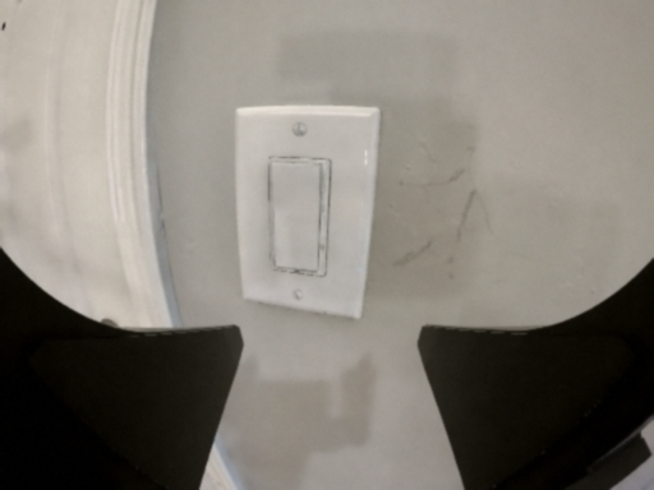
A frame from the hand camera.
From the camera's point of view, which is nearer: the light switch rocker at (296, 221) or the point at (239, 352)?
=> The point at (239, 352).
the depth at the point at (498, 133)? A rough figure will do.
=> 13 centimeters.
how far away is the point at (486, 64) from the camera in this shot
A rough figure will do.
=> 11 centimeters.
